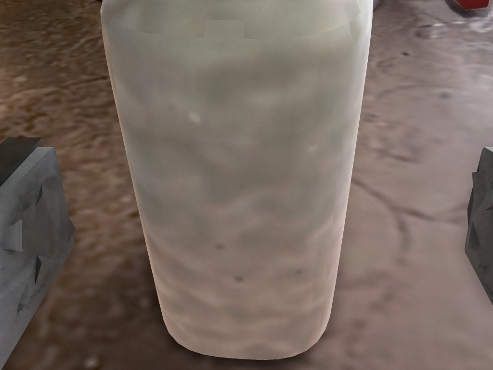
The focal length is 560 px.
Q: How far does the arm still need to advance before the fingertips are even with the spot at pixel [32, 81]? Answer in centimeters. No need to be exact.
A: Estimated 7cm.
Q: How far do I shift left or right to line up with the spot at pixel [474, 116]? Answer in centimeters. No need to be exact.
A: About 4cm to the right.
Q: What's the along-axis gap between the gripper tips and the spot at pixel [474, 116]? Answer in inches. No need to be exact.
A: It's 2in.
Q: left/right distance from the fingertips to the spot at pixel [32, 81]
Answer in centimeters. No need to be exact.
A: I'd say 6cm to the left.
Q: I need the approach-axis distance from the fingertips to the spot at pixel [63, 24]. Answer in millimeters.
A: 94mm from the fingertips.
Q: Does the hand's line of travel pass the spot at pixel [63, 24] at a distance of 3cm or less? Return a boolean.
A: false
